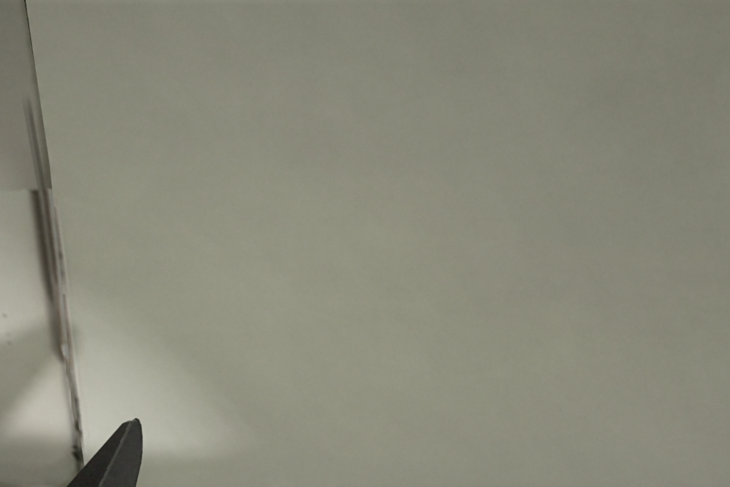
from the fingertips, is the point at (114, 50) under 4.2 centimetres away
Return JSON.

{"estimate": false}

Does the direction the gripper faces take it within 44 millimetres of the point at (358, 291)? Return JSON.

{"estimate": true}

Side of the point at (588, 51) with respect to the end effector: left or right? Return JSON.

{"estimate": "right"}

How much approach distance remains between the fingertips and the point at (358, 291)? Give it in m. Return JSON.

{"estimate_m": 0.052}

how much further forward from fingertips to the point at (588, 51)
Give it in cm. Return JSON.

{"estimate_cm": 4.3}

